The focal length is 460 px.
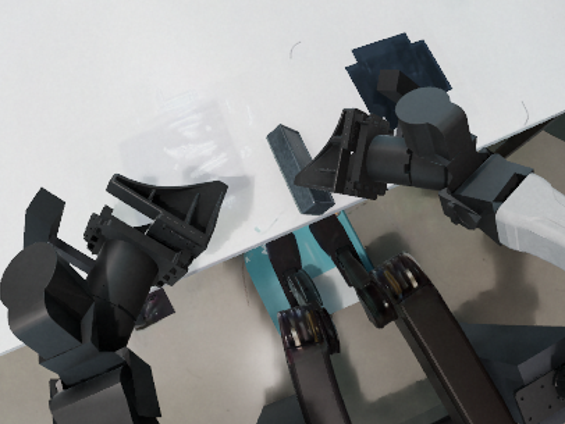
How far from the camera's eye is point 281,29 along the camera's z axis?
708mm

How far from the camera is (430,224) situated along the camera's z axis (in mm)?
1390

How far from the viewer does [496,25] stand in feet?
2.293

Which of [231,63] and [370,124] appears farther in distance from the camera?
[231,63]

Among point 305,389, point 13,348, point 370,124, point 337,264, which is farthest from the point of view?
point 337,264

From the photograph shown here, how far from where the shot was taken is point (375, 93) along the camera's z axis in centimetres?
67.6

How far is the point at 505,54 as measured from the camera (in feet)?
2.249

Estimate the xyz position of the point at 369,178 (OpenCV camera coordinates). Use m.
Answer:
(0.103, -0.039, 0.535)

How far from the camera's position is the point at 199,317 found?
1361mm

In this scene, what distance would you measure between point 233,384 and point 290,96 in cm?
95.1

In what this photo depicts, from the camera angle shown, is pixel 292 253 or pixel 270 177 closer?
pixel 270 177

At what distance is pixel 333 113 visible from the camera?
0.672 metres

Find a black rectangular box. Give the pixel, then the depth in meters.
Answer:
(290,166), 0.596 meters

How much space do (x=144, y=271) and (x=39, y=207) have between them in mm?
105

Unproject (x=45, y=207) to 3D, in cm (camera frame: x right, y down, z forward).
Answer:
(-19.2, -0.2, 33.9)

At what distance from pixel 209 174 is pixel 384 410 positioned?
0.985m

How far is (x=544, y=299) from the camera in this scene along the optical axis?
131.7 cm

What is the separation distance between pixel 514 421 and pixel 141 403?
72.4cm
